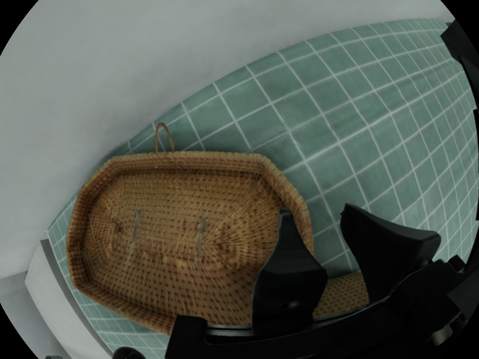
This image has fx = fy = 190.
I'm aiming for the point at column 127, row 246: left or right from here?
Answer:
Should be left.
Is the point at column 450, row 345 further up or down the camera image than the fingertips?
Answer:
In the camera image, the point at column 450, row 345 appears further down.
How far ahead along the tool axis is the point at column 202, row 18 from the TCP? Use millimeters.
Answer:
47 mm along the approach axis.
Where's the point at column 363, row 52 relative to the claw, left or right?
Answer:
The point at column 363, row 52? right.
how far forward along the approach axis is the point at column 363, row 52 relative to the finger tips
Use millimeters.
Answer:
I'd say 139 mm.
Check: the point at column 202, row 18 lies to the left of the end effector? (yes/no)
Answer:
Yes
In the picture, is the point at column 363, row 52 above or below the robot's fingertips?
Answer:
The point at column 363, row 52 appears above the robot's fingertips in the picture.
